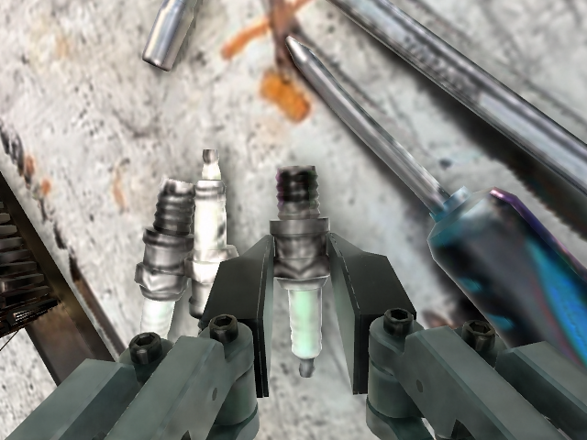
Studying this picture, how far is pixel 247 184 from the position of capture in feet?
0.48

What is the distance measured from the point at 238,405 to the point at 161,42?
0.12m

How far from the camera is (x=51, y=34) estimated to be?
16.6 cm

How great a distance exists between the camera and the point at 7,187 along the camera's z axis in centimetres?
18.0

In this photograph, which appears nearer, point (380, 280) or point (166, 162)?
point (380, 280)

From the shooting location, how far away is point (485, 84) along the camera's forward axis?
0.11m

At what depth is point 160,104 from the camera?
0.506ft

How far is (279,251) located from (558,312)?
0.256ft

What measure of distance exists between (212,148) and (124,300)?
0.08 metres

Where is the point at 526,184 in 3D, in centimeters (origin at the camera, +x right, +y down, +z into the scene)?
(7.0, -1.1, 11.9)

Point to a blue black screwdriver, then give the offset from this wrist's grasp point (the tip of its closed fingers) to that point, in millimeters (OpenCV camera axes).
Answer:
(526, 298), offset (58, 13, -36)

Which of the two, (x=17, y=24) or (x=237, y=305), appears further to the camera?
(x=17, y=24)

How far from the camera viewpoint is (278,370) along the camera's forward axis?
152 mm

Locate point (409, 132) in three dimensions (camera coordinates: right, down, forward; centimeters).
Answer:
(3.7, -2.8, 12.8)

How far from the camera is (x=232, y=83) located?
0.14 metres

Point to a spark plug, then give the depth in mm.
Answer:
[297,265], 124 mm

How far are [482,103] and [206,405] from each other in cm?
10.3

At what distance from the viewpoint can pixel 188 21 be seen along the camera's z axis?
0.14 metres

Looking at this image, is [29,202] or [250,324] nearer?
[250,324]
